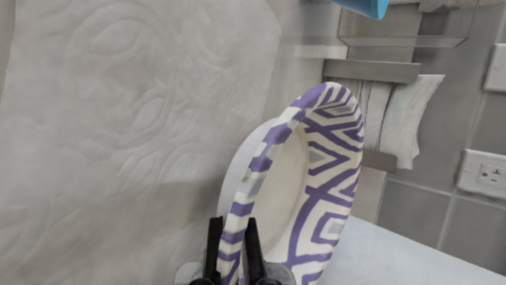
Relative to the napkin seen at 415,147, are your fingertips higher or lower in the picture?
lower
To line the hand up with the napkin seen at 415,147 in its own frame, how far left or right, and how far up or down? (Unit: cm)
right by 29.6 cm, then down by 6.9 cm
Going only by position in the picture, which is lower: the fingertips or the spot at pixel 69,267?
the spot at pixel 69,267
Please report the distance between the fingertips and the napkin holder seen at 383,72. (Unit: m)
0.298 m
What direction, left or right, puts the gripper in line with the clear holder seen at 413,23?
right
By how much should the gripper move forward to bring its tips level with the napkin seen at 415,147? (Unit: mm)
261 mm
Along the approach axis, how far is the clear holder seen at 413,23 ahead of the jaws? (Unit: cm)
25.9 cm
